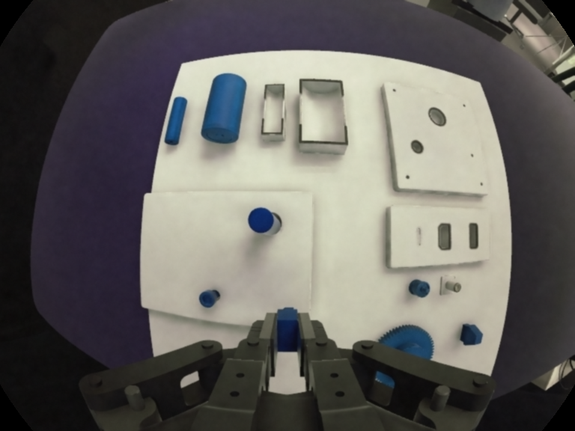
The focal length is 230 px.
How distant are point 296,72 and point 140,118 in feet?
0.612

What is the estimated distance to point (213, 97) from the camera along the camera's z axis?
17.0 cm

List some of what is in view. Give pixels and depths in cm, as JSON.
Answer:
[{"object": "small blue block", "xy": [470, 331], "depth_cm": 14.7}, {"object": "blue flanged cylinder", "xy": [422, 289], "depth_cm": 15.6}, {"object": "large blue cylinder", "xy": [223, 120], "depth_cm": 16.7}, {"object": "medium blue peg", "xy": [262, 218], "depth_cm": 13.7}, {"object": "small blue cylinder", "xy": [179, 103], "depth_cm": 19.2}]

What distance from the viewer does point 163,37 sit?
0.235 meters

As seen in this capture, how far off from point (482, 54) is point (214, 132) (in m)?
0.415

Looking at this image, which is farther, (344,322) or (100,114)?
(100,114)

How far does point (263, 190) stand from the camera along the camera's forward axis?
0.190 m

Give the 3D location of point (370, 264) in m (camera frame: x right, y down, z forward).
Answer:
(0.068, 0.040, 0.177)

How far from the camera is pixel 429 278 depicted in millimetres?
172

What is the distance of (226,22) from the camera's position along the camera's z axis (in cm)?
22.9

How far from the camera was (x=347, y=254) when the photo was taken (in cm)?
17.9

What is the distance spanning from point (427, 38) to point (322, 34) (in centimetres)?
15.5

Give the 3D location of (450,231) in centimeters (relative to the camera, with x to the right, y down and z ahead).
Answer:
(14.3, 1.4, 16.7)

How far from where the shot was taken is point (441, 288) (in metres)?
0.168

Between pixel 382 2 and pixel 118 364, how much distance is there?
617 mm

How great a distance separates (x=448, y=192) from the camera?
0.174 m

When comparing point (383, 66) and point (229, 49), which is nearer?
point (383, 66)

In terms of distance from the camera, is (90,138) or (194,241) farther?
(90,138)
